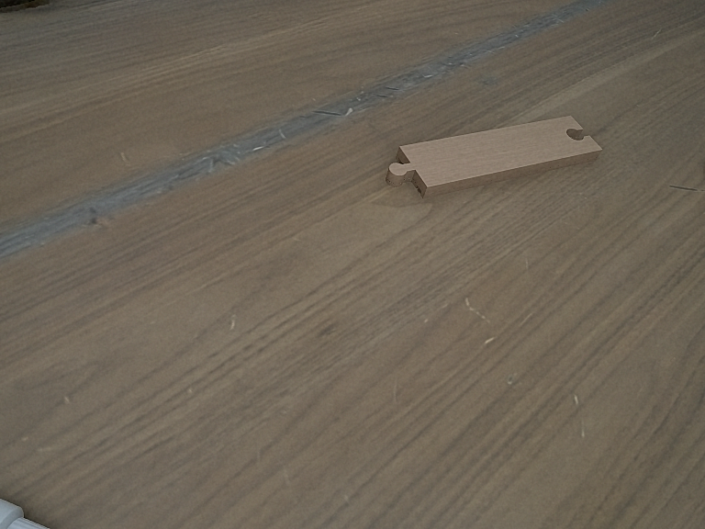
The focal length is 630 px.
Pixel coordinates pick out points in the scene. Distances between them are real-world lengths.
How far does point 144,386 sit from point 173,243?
86mm

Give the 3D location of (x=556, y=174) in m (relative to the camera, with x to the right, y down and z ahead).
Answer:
(0.144, -0.063, 0.442)

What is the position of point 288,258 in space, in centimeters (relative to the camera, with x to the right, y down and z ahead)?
(-3.6, -0.3, 35.2)

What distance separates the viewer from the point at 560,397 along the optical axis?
1.074 feet

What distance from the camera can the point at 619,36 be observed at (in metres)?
0.587

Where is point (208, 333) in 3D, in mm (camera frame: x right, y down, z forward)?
(-72, 35, 313)

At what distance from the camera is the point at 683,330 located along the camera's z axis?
372 mm

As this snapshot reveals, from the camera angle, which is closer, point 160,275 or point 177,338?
point 177,338

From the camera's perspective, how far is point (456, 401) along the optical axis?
12.38 inches

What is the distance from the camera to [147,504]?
25.8 cm

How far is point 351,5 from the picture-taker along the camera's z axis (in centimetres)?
53.3

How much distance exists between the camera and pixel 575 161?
0.448 m

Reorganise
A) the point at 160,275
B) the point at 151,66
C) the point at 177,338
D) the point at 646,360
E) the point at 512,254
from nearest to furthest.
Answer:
the point at 177,338 → the point at 160,275 → the point at 646,360 → the point at 512,254 → the point at 151,66

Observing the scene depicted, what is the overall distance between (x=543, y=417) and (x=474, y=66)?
30.5cm

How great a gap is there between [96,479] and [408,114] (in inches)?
12.32

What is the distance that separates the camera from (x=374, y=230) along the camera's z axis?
377mm

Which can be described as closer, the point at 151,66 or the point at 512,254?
the point at 512,254

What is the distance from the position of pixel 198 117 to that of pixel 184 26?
10.5cm

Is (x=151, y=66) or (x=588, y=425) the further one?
(x=151, y=66)

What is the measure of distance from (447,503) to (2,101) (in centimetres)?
34.8

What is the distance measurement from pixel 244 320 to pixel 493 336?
0.135m

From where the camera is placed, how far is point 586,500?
0.294 m

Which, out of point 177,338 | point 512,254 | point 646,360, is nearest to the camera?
point 177,338
